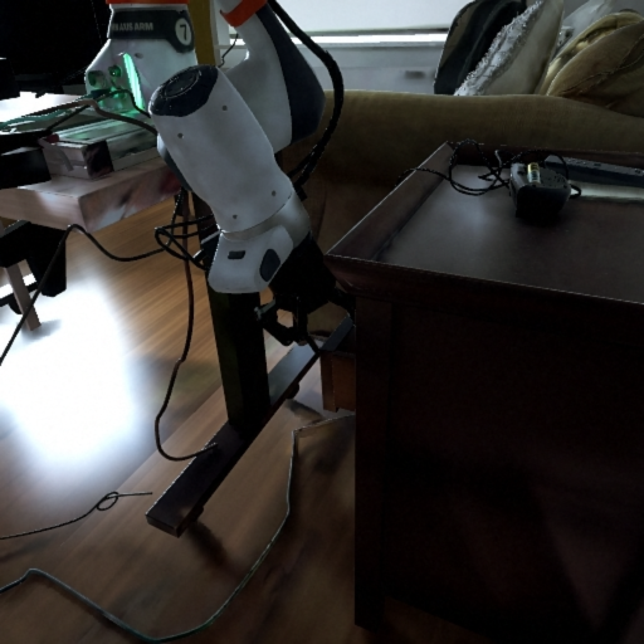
Query: State how much farther from the camera the sofa cushion at (599, 81) is than pixel (625, 580).
Result: Around 41.4 centimeters deeper.
Query: What is the distance between the camera and the black remote control at (625, 177)?
Result: The depth is 65.3 centimeters.
Query: Now find how far the black remote control at (625, 177) is from the sofa cushion at (599, 81).
Result: About 43.6 centimeters.
Query: distance from camera to pixel (297, 268)?
Result: I'd say 52.3 centimeters.
Query: I want to know how far pixel (625, 297) is from the camera.
Result: Its depth is about 43.1 centimeters.
